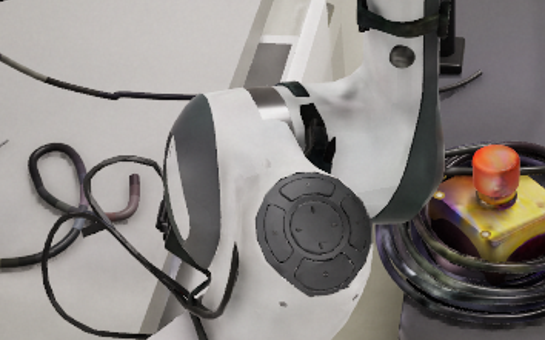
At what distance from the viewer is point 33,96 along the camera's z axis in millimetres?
1236

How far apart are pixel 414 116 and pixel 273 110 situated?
90 millimetres

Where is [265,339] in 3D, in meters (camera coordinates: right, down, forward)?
(-0.004, 0.100, 0.695)

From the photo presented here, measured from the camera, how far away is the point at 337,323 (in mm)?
694

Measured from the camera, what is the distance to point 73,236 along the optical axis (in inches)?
41.60

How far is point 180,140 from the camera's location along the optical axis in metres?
0.728

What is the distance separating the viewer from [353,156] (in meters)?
0.734

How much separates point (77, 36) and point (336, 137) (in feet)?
2.128

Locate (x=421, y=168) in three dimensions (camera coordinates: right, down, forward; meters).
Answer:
(0.095, -0.001, 0.748)

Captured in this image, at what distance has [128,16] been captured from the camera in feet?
4.375

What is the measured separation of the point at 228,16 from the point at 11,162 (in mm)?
307

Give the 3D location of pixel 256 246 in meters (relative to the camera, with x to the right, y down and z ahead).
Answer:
(-0.009, 0.043, 0.653)

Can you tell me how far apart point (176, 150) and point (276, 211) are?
10.0cm

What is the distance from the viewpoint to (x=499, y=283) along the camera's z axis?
0.902 meters

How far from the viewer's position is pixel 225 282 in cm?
69.5

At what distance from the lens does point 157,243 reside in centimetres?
105.0
